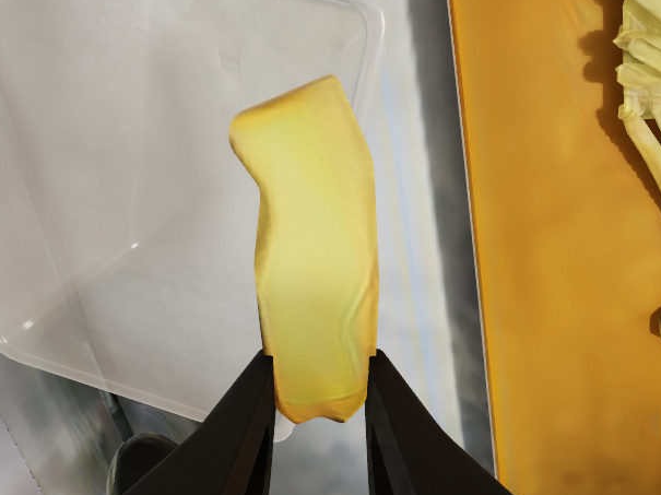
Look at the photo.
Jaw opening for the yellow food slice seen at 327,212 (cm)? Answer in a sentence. Measured across, the yellow food slice seen at 327,212 comes to 2.3 cm.
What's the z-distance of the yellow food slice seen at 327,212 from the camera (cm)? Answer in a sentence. From the viewpoint of this photo, the yellow food slice seen at 327,212 is 8.3 cm away.
